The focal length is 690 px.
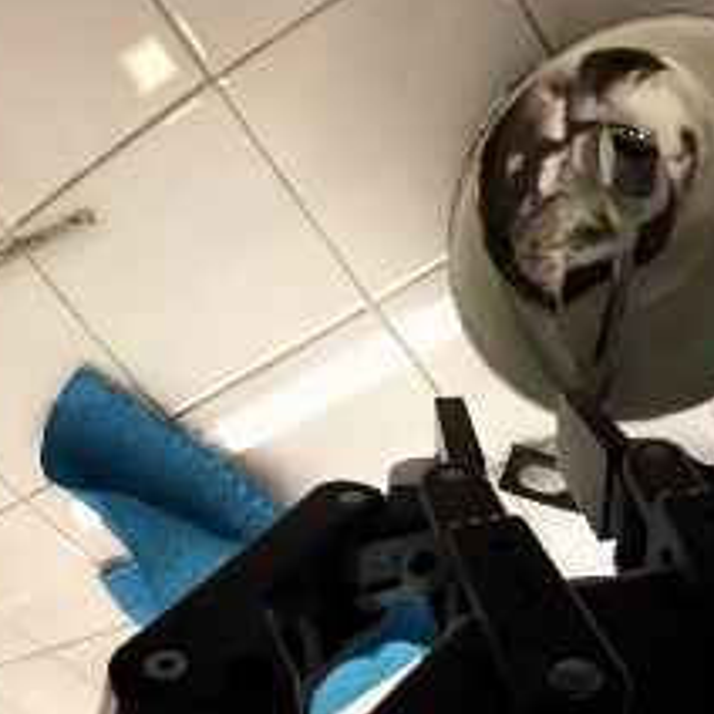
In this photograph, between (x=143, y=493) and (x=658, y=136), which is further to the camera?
(x=143, y=493)

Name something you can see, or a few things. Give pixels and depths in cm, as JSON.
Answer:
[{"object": "spoon", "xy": [631, 159], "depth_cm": 24.2}]

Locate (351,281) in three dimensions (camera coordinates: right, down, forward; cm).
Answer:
(-0.2, -3.1, 28.0)

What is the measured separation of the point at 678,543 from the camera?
0.090 m

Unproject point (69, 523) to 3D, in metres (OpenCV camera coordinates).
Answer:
(-0.157, 0.096, 0.356)

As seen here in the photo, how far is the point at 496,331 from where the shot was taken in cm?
23.7

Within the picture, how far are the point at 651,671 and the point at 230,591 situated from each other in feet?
0.182

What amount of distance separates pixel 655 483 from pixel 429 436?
215mm

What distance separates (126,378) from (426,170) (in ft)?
0.531

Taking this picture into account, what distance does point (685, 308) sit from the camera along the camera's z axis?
26.2 cm

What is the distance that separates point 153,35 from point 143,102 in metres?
0.026

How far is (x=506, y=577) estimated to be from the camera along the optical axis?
3.37 inches

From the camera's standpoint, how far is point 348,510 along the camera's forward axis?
11.2 cm

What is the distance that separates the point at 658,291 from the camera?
27.3 cm

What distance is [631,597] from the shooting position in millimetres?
87

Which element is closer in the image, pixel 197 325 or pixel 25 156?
pixel 25 156

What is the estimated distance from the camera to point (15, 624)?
0.413 metres

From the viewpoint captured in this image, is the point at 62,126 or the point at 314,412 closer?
the point at 62,126
